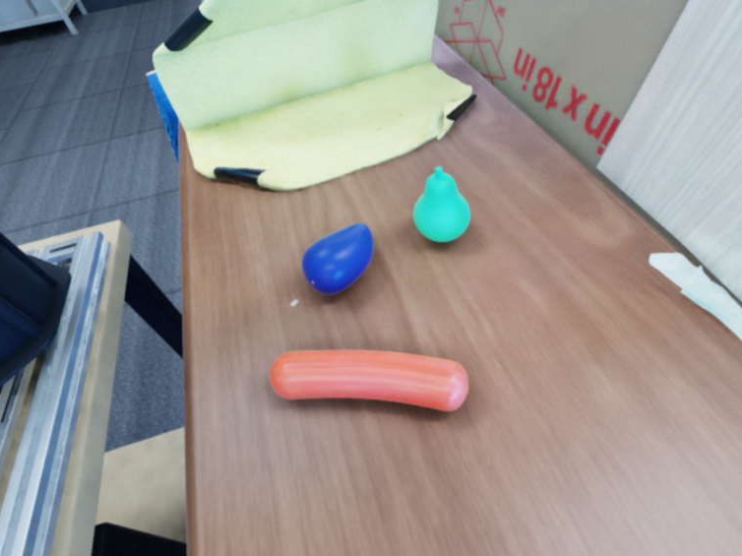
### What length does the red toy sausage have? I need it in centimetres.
10.7 cm

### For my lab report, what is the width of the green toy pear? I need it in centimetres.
3.8 cm

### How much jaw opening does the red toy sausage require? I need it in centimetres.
2.6 cm

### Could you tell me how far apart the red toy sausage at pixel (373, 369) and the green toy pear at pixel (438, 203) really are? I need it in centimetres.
12.4 cm

